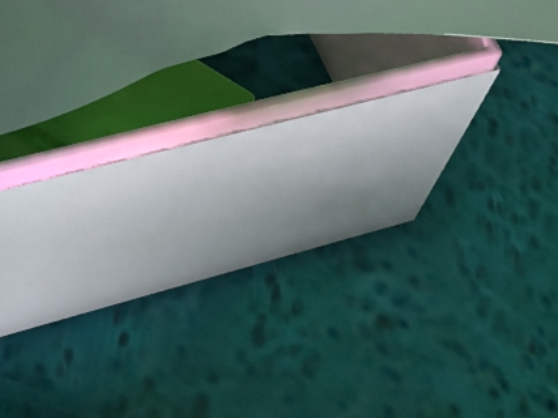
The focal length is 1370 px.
### Compute the depth of the surface at column 252, row 218 in camera coordinates. (in metres)
0.358

### From the camera, how far is the surface at column 503, row 209, in metres?
0.412

### Range to the surface at column 30, row 32, in metres?
0.315

### Which is more close to camera, the surface at column 458, row 118 or the surface at column 299, row 51?
surface at column 458, row 118

### Could you estimate how far the surface at column 315, row 239 is from the camera, in metres?
0.387

### What distance separates the surface at column 494, row 260 from the camera, in metres?
0.402

